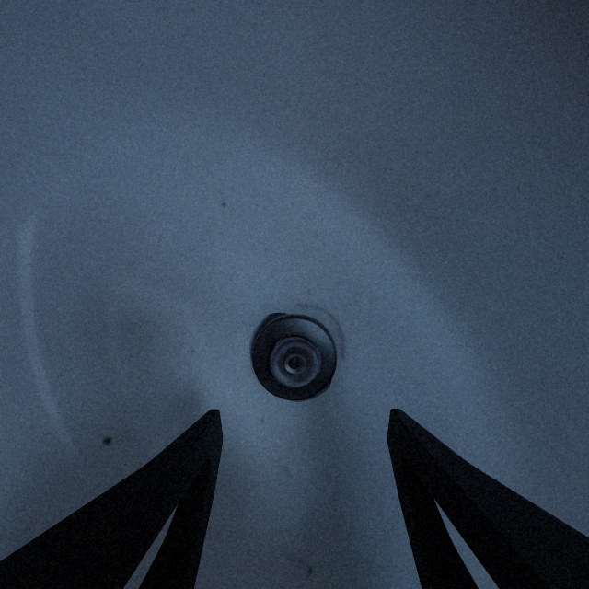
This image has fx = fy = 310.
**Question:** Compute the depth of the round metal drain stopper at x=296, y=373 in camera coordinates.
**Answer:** 167mm.

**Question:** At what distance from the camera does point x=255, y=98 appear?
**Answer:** 133mm.

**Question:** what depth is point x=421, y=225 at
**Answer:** 130mm.

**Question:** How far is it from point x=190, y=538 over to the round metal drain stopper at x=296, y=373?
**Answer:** 93mm.

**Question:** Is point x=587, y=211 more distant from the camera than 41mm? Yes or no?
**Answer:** Yes.

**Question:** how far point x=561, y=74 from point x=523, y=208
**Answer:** 35mm.

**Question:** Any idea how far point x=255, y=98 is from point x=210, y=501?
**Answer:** 151mm.

